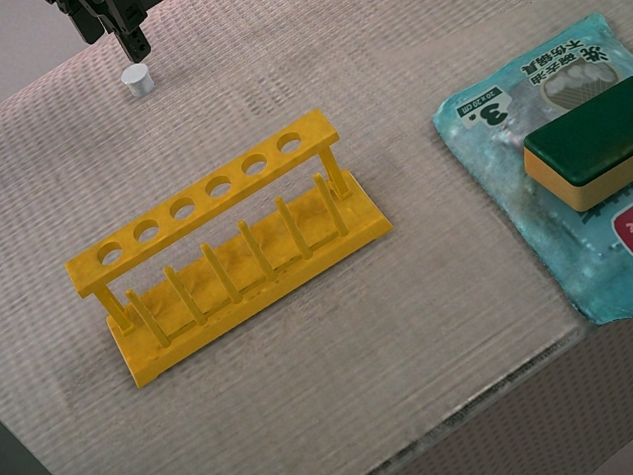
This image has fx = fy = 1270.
Operator: If I'm looking through this camera, how far away is the yellow test tube rack at pixel column 252, row 257?
Robot: 39.3 inches
Operator: What depth does the camera see the point at column 355, row 199 at?
Robot: 39.5 inches
Operator: Now determine: the point at column 524, row 226 or the point at column 92, row 11, which is farther from the camera?
Robot: the point at column 92, row 11
Operator: How far does the point at column 452, row 127 lie from the point of view of this shot?
Robot: 40.3 inches
Operator: How far do you reckon the yellow test tube rack at pixel column 252, row 257 is from the point at column 264, row 183?
Robot: 2.9 inches
Operator: Is distance camera to the point at column 264, row 183 smaller than 30 inches? Answer yes or no.
Robot: no
Operator: Compute the depth of the point at column 144, row 293 in camera coordinates.
Robot: 39.9 inches
Operator: How far does the camera sit from the point at column 144, row 361?
Robot: 38.2 inches
